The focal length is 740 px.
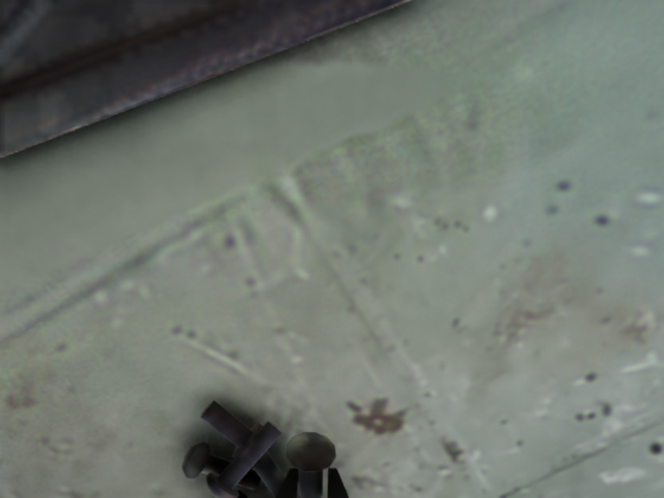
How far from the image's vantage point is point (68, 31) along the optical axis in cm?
13.0

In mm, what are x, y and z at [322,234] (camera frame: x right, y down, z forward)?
(-2, -3, 150)

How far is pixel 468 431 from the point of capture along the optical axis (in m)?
0.169

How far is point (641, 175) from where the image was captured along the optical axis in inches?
5.81

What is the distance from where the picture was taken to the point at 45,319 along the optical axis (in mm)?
156

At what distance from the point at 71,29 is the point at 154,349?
6.8cm

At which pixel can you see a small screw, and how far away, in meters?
(318, 456), 0.128 meters

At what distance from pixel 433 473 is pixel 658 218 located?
76mm

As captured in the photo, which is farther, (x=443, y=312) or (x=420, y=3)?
(x=443, y=312)

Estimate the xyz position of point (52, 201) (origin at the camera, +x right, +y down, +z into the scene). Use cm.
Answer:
(-5.6, -0.9, 14.6)

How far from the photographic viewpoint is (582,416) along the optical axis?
0.168 meters

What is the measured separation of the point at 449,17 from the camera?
0.136 metres

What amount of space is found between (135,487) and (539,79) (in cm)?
12.7

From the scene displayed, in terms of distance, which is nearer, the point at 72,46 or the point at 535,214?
the point at 72,46

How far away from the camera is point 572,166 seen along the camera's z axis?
147 mm

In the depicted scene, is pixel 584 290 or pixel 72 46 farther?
pixel 584 290

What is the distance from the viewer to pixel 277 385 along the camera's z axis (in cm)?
16.3

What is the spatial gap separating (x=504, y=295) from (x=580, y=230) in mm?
21
